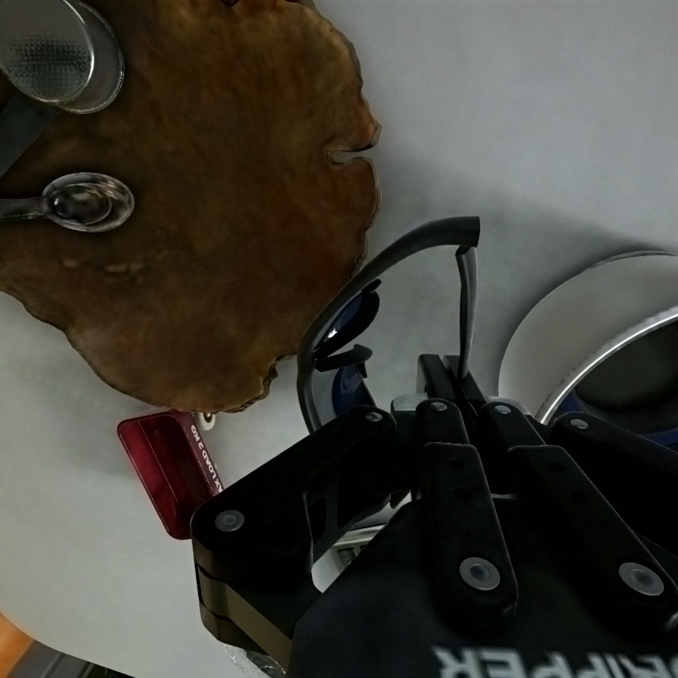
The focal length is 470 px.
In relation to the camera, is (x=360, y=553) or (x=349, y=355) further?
(x=349, y=355)

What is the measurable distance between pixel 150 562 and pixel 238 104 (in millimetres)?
376

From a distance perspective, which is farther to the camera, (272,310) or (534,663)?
(272,310)

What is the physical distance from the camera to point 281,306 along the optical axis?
0.881ft

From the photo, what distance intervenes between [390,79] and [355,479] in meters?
0.217

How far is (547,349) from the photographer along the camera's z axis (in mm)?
222

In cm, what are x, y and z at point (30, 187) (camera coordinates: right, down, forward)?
(-18.4, -9.0, 27.8)

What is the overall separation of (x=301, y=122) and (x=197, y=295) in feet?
0.413

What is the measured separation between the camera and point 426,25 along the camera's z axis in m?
0.238

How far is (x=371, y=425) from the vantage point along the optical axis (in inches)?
4.64

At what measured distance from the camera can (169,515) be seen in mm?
337

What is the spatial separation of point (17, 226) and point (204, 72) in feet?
0.482

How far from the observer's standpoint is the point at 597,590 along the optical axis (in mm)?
73

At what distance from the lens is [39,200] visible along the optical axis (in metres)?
0.266

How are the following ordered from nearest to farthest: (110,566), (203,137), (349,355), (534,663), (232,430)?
(534,663)
(349,355)
(203,137)
(232,430)
(110,566)

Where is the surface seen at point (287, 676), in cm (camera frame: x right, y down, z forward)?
(-0.8, 5.0, 6.9)

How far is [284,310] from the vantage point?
0.879ft
